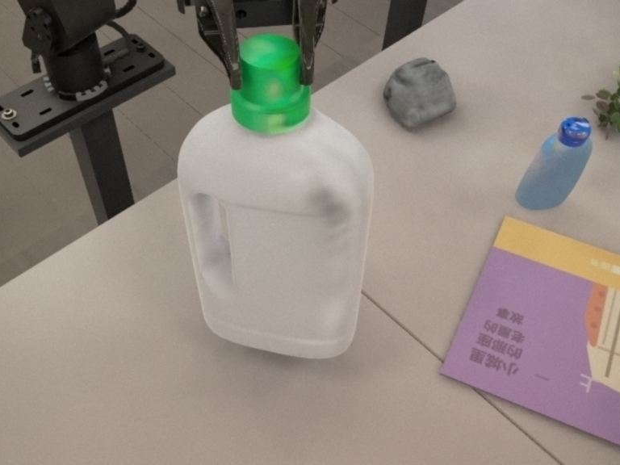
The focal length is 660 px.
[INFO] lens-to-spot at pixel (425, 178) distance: 70.8 centimeters
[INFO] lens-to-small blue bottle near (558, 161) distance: 62.6 centimeters
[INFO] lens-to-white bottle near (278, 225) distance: 40.7 centimeters
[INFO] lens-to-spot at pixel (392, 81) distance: 75.5 centimeters
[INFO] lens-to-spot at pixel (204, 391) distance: 54.8 centimeters
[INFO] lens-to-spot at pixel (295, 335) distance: 49.1 centimeters
